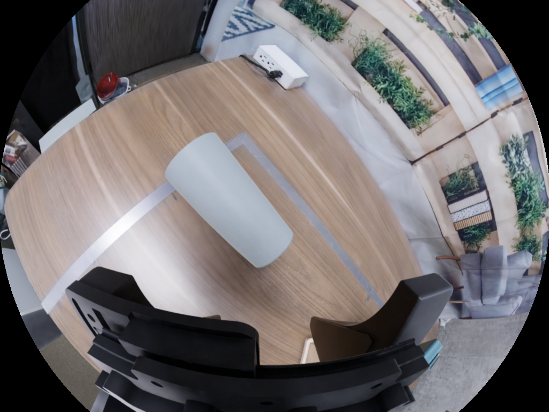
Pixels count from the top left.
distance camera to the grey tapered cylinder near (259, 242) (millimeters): 220
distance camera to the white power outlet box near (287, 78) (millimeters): 390
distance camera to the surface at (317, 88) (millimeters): 440
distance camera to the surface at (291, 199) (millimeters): 342
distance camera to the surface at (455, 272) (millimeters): 458
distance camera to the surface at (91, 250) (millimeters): 171
